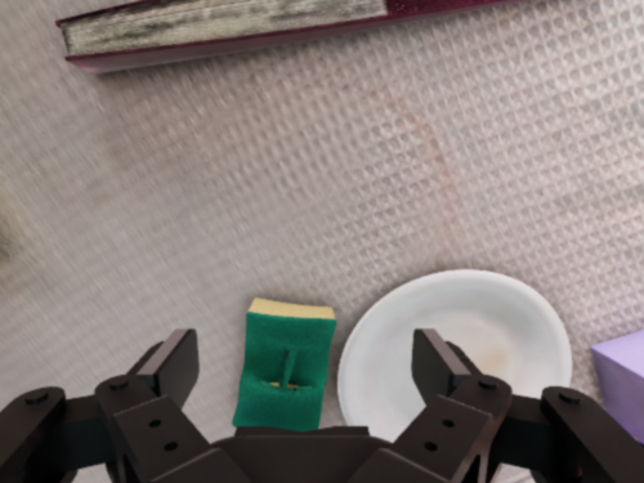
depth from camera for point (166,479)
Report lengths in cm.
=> around 5.7 cm
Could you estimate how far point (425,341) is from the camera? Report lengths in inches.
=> around 5.1 in
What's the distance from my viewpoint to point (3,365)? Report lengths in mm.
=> around 277 mm
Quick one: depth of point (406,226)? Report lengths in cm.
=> around 26.9 cm
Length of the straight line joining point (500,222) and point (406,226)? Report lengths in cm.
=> around 6.7 cm
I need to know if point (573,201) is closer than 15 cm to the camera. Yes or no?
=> no
